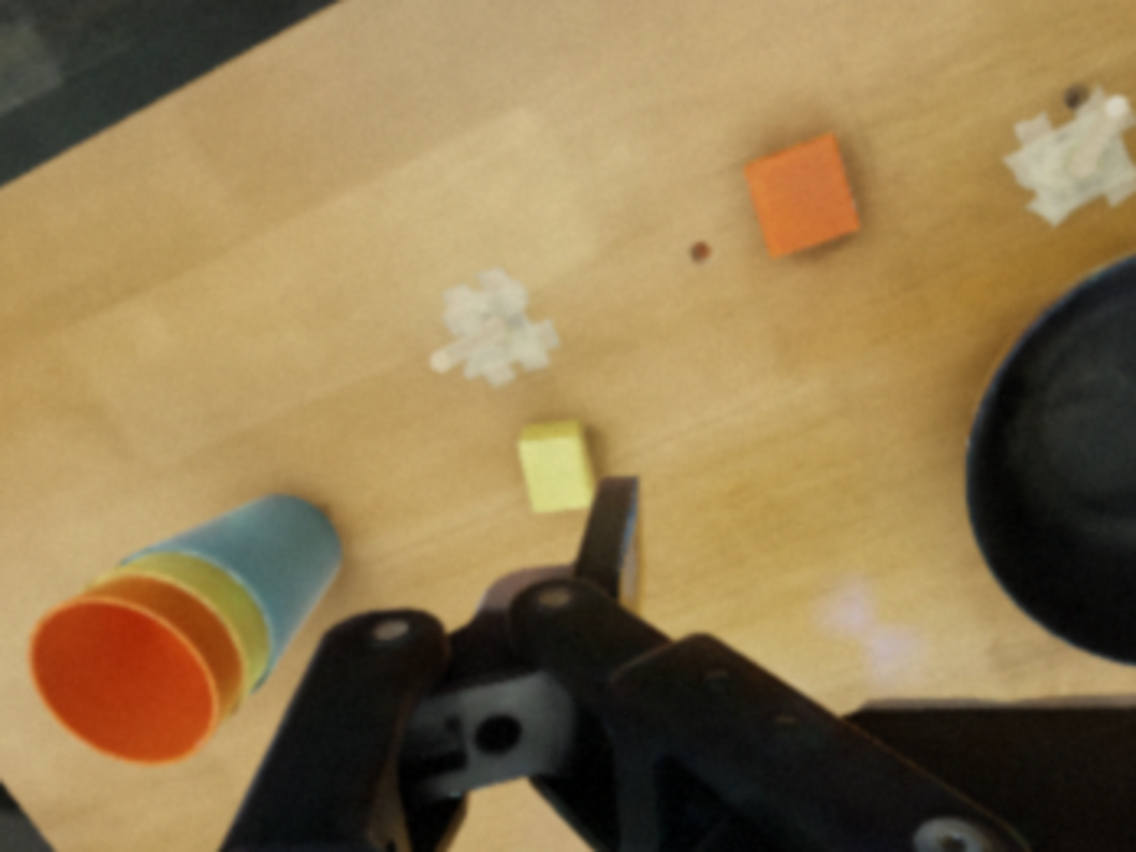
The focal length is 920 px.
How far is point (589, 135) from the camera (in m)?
0.383
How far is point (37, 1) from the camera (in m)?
1.126
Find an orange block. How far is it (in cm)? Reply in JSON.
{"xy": [788, 210], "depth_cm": 35.7}
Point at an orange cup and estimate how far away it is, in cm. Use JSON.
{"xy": [102, 661], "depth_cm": 38.8}
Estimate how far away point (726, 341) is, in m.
0.407
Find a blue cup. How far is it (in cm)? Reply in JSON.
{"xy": [292, 576], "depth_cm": 41.2}
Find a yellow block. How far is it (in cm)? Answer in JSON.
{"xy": [546, 445], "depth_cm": 40.5}
